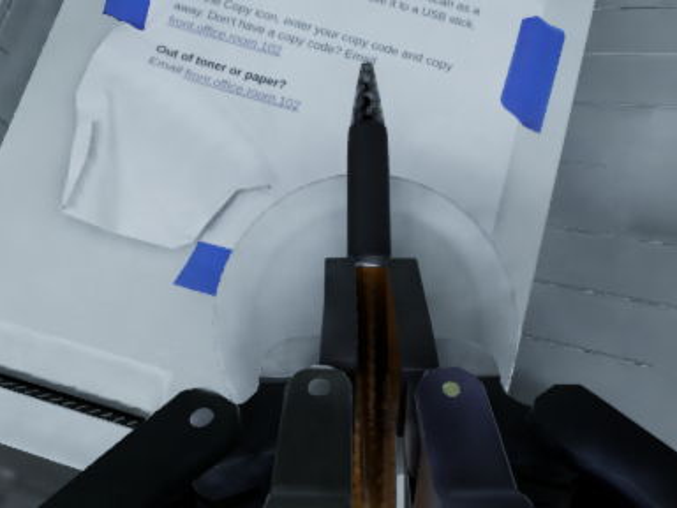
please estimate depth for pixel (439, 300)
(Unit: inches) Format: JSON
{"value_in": 6.3}
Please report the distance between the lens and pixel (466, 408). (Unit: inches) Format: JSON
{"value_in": 3.4}
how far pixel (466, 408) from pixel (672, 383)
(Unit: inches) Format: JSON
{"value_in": 10.7}
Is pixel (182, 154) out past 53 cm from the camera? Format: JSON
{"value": false}
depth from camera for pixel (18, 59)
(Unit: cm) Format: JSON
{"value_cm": 29.1}
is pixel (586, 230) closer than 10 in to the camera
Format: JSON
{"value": false}
